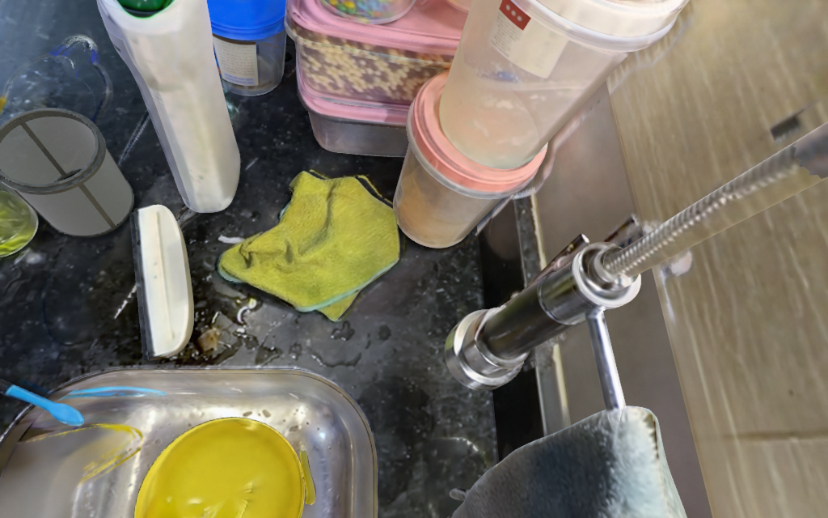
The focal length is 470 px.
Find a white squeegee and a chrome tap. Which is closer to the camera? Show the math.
White squeegee: at (158, 304), depth ~ 41.6 cm
Chrome tap: at (610, 272), depth ~ 17.0 cm
Comparison: 17.0 < 41.6
Answer: chrome tap
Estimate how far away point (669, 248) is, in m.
0.142
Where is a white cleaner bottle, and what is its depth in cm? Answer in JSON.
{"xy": [158, 41], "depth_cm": 27.6}
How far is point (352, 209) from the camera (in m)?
0.476
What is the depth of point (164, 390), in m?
0.495
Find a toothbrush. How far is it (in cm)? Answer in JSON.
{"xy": [66, 410], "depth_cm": 37.4}
